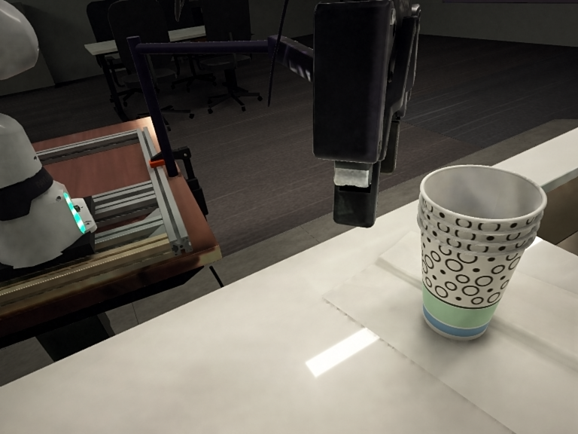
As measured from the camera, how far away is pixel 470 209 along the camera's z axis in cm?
34.4

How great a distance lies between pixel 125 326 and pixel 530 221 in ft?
5.309

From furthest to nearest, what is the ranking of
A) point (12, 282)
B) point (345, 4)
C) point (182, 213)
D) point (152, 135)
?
point (152, 135), point (182, 213), point (12, 282), point (345, 4)

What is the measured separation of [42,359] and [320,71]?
1.753m

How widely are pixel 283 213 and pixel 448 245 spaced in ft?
6.275

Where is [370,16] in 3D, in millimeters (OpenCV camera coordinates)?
(28, -68, 128)

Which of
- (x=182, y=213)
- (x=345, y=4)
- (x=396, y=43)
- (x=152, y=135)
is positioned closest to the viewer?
(x=345, y=4)

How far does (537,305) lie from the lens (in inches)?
14.66

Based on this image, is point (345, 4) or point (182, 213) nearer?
point (345, 4)

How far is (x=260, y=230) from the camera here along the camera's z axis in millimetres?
2072

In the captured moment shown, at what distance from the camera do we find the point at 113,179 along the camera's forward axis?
1.049 m

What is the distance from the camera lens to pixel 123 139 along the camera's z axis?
1258 millimetres

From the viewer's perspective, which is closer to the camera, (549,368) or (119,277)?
(549,368)

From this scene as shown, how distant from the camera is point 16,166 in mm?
581

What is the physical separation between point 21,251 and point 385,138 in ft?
2.220

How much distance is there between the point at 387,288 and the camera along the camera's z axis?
1.353 feet

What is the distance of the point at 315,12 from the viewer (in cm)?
13.4

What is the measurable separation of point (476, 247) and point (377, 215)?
1830 millimetres

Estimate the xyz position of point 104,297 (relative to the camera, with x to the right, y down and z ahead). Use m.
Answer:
(-0.341, 0.148, 0.690)

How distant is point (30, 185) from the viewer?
1.980ft

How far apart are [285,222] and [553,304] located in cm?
176.2

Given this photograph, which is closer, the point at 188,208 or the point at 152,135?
the point at 188,208

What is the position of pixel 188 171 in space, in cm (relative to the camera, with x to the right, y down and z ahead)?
(-28.2, -12.8, 105.0)
